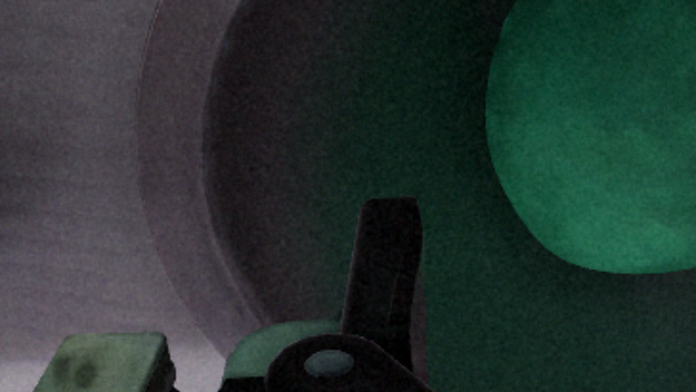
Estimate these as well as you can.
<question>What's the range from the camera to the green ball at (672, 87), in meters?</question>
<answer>0.219 m</answer>
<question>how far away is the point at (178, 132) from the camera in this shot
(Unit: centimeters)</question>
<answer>21.9 cm</answer>
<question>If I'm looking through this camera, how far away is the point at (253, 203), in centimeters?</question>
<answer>24.8 cm</answer>
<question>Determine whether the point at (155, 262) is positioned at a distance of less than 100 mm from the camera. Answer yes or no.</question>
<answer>no</answer>
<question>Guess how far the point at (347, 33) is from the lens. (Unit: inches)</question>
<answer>10.3 in</answer>
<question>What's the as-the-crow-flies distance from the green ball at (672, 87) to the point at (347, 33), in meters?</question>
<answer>0.071 m</answer>
